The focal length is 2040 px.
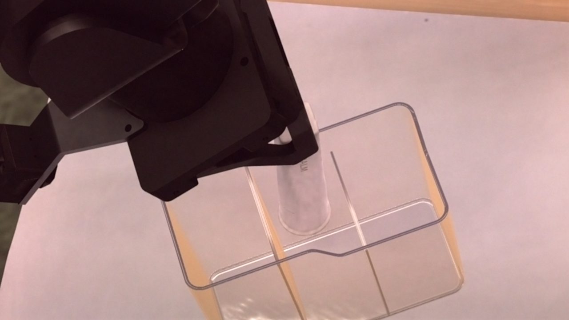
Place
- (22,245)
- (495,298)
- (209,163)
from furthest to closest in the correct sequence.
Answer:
(22,245), (495,298), (209,163)

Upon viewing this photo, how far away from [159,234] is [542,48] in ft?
0.742

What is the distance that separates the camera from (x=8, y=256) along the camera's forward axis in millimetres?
1090

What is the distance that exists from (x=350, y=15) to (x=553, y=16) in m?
0.111

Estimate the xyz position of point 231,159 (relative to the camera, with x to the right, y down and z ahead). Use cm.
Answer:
(-2.3, 0.0, 87.7)

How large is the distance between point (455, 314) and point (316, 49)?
0.589ft

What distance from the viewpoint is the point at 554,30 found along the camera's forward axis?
1092 mm

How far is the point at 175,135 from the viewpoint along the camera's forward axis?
2.710 feet

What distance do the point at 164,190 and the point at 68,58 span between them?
93 millimetres

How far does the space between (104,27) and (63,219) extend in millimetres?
364

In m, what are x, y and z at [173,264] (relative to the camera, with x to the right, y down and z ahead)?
(-0.058, 0.055, 1.068)

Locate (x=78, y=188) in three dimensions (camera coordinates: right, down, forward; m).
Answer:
(-0.111, 0.015, 1.101)

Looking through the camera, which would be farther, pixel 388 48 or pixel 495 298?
pixel 388 48

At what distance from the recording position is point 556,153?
1.056 metres

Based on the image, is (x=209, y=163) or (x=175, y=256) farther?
(x=175, y=256)

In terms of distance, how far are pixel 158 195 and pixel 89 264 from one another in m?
0.260

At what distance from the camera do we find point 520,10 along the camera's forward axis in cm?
112.6

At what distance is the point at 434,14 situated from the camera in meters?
1.111

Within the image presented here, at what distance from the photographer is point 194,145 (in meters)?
0.819

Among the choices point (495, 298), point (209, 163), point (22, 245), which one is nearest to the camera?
point (209, 163)

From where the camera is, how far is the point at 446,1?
1138 mm

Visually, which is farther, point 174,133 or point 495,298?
point 495,298

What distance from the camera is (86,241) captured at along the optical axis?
3.558ft
